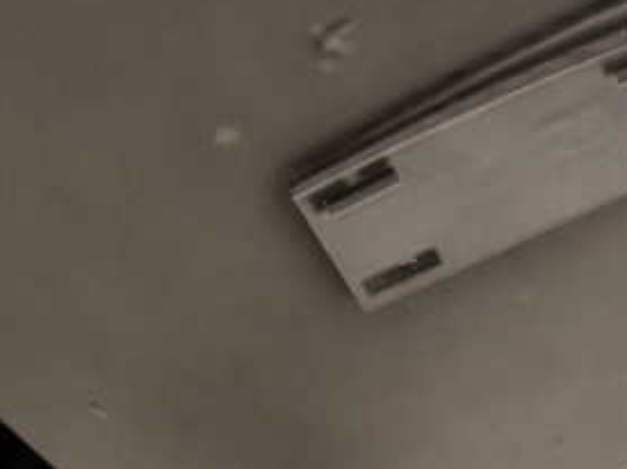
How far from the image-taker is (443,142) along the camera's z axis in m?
0.088

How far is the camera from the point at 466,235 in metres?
0.095

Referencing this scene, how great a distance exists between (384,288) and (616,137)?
0.166 ft

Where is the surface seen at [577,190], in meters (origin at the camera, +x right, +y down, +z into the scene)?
(0.046, -0.009, 0.090)

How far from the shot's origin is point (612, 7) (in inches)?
3.14

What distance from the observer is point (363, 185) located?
0.094m

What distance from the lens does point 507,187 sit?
9.1 centimetres

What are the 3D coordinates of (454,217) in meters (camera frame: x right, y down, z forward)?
(0.024, -0.003, 0.093)

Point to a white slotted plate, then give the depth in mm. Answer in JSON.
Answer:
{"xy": [550, 135], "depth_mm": 86}

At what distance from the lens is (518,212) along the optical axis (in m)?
0.092

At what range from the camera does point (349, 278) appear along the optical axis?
99 mm

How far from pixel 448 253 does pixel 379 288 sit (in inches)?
0.56

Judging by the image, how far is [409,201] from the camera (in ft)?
0.303
